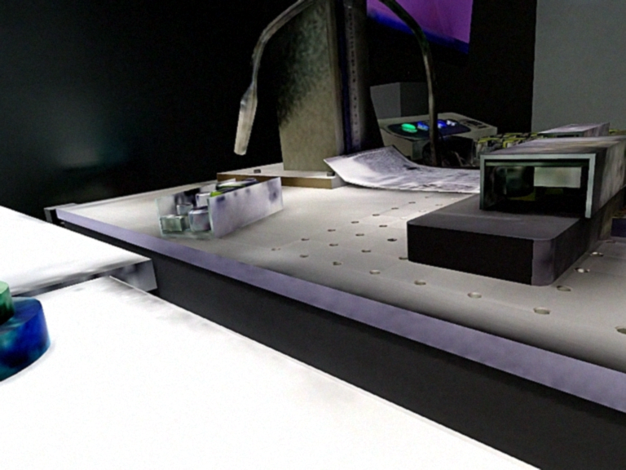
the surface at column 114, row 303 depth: 0.256 m.
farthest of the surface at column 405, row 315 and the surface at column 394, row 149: The surface at column 394, row 149.
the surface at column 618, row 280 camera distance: 0.176 m.
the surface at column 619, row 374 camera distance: 0.118 m.
